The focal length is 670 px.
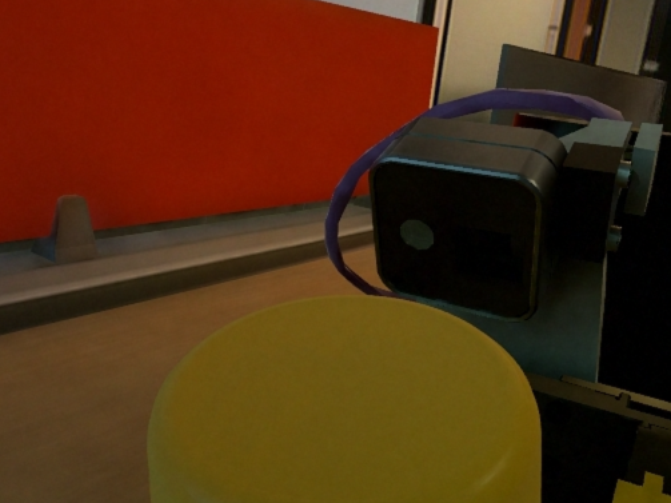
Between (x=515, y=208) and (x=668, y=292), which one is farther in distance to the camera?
(x=668, y=292)

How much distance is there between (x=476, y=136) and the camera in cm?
15.6

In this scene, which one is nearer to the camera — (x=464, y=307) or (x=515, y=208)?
(x=515, y=208)

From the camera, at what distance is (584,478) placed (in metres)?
0.169

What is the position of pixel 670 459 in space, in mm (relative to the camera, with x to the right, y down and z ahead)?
(72, 45, 147)

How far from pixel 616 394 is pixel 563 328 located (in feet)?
0.069

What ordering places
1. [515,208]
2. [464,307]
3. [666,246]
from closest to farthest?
[515,208]
[464,307]
[666,246]

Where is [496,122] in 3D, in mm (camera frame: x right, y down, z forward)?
(376, -302, 1559)

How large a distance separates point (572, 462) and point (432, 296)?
53 mm

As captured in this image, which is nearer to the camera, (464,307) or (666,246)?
(464,307)

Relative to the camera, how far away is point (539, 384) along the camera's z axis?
6.86 inches

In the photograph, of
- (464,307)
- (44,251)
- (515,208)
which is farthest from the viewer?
(44,251)

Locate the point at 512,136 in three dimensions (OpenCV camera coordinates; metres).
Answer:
(0.041, -0.026, 0.154)

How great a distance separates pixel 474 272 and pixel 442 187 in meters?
0.028

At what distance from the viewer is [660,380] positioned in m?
0.253

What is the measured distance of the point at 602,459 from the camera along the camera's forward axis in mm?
166

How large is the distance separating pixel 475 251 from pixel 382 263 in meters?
0.024

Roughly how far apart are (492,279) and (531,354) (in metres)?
0.040

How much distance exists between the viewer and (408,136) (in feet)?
0.524

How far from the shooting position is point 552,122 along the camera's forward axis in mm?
228

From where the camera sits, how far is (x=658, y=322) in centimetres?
25.7

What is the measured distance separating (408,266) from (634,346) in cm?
14.7

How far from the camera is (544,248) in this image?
0.493 ft
